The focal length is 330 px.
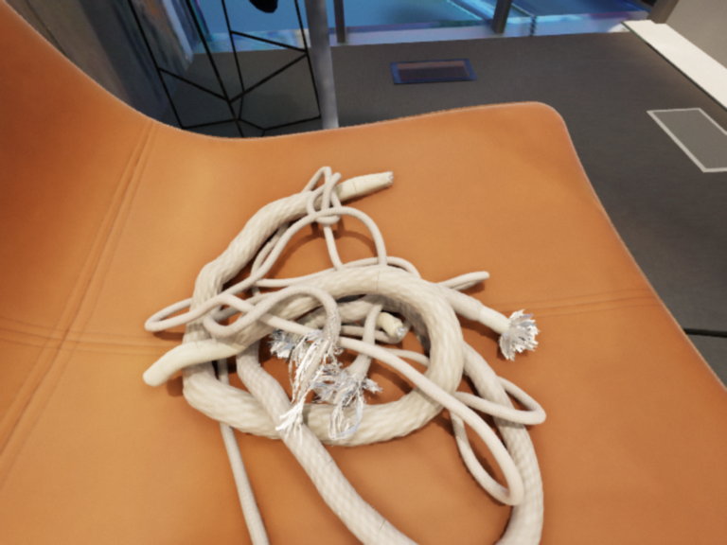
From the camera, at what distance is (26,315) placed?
0.636ft

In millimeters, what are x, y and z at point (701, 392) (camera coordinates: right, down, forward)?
(199, 70, 191)

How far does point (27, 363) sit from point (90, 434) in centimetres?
5.5

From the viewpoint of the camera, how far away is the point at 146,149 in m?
0.276

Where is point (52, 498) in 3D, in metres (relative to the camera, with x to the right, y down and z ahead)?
(-0.152, 0.111, 0.159)

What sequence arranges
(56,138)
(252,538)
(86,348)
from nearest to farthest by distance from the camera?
(252,538) < (86,348) < (56,138)

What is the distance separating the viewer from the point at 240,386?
213mm

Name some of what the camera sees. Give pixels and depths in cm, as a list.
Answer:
- stool (277, 72): 129.4 cm
- long white cord (465, 398): 17.7 cm
- braided white rope (338, 493): 15.4 cm

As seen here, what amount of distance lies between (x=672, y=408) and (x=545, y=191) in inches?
7.00

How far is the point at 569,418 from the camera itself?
7.40 inches

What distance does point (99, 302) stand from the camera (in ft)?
0.723

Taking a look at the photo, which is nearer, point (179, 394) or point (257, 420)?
point (257, 420)

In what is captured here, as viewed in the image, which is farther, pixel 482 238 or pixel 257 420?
pixel 482 238

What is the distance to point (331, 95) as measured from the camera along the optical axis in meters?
1.002

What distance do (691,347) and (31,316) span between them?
41.5 cm

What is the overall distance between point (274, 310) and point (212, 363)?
2.67 inches

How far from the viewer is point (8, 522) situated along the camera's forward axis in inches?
5.82

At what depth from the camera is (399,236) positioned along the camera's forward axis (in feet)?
0.885
